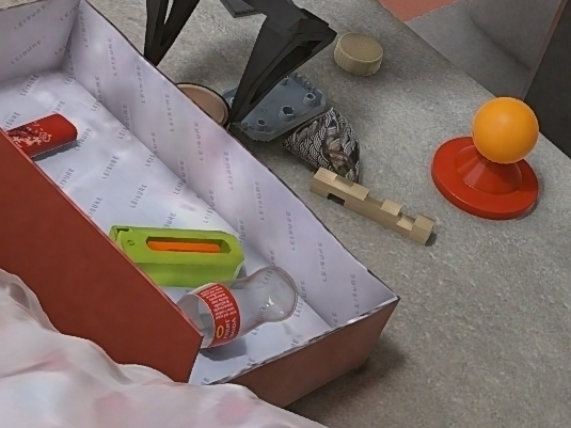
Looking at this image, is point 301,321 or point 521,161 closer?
point 301,321

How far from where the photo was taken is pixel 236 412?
0.595 meters

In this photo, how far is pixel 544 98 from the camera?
132.4 cm

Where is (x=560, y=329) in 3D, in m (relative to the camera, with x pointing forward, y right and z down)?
(0.919, 0.162, 0.068)

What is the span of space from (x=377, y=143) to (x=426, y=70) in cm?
9.5

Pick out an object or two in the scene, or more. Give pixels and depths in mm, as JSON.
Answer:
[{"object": "black patterned fabric pouch", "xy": [334, 151], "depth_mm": 948}, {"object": "round wooden disc", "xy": [363, 50], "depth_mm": 1047}, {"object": "orange ping pong ball", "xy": [505, 142], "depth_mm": 949}, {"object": "clear plastic bottle", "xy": [215, 315], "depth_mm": 805}, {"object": "red cone", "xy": [481, 184], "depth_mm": 974}]

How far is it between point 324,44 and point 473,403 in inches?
9.16

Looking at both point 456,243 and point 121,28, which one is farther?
point 121,28

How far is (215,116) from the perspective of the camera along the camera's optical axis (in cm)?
97.7

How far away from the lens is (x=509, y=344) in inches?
35.45

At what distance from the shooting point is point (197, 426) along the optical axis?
1.941ft

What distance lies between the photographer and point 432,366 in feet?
2.869

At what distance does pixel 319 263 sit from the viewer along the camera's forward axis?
0.866 metres

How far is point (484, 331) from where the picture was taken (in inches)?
35.57

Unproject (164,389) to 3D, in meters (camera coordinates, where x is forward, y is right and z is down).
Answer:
(0.598, -0.046, 0.067)

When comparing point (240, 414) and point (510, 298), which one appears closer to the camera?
point (240, 414)

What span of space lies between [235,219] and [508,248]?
0.575 feet

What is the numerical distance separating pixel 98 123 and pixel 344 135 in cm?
14.9
